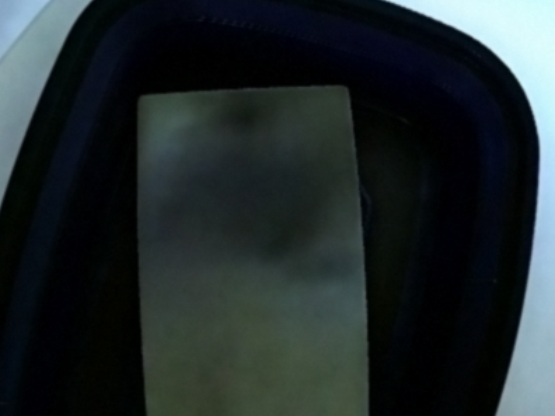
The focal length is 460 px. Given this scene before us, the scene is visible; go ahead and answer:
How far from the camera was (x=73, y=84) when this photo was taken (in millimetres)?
120

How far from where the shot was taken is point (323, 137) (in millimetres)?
137

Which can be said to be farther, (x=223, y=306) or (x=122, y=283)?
(x=122, y=283)

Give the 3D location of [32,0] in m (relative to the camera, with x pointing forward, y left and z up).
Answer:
(0.155, 0.100, 0.086)

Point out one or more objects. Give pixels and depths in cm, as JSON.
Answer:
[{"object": "sponge", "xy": [205, 182], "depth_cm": 13.3}]

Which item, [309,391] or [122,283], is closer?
[309,391]

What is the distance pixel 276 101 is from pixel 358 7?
3.9cm

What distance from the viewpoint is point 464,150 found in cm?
14.5

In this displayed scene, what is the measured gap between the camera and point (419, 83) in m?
0.141

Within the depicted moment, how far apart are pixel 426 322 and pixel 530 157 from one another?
0.063 m

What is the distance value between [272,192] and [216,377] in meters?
0.057

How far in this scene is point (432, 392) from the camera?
0.419ft

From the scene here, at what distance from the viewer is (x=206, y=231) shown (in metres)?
0.131

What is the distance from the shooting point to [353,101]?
0.165 metres

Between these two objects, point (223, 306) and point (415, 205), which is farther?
point (415, 205)

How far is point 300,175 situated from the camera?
0.135 metres

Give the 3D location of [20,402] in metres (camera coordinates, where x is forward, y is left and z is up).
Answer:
(0.115, 0.076, -0.061)

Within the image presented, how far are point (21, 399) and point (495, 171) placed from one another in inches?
6.35
